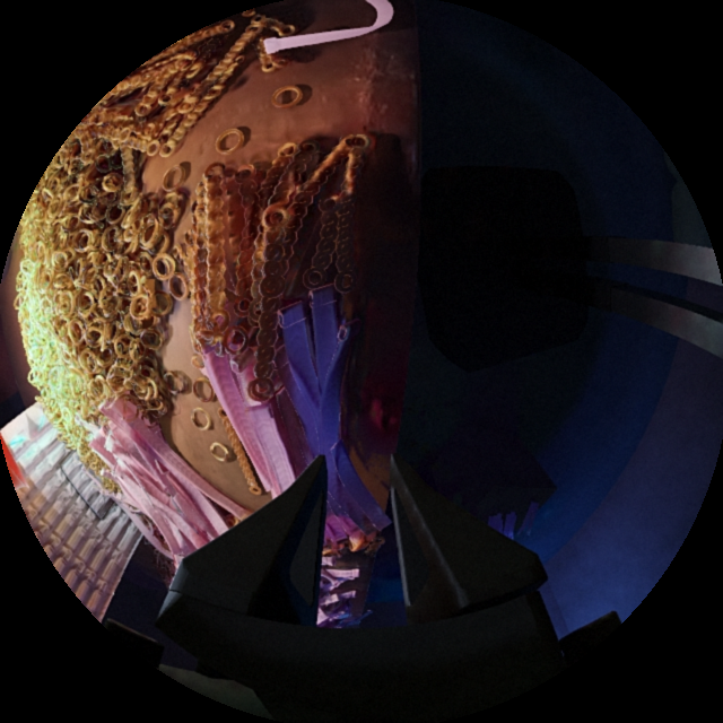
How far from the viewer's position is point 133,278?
189mm

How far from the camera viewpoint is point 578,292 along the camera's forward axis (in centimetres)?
38.9

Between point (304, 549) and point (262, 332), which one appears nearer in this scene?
point (304, 549)

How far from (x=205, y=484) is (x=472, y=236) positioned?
0.794 metres

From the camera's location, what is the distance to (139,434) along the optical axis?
0.230 meters

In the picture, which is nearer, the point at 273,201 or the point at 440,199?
the point at 273,201

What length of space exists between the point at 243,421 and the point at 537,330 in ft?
2.759

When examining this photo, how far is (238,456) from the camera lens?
10.54 inches

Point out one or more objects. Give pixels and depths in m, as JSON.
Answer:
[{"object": "pink strap", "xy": [139, 426], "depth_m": 0.230}]

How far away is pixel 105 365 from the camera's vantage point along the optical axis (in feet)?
0.600

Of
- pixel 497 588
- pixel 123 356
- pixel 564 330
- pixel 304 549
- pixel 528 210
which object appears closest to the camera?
pixel 497 588

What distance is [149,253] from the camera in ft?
0.595

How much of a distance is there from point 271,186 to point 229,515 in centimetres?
42.8

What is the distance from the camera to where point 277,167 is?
0.151 m

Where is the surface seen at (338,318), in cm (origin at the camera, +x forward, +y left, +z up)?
(19.9, 1.8, 3.4)

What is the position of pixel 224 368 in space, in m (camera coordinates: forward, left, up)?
(0.176, 0.105, -0.006)

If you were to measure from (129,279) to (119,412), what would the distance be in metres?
0.157

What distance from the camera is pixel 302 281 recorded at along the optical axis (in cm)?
17.5
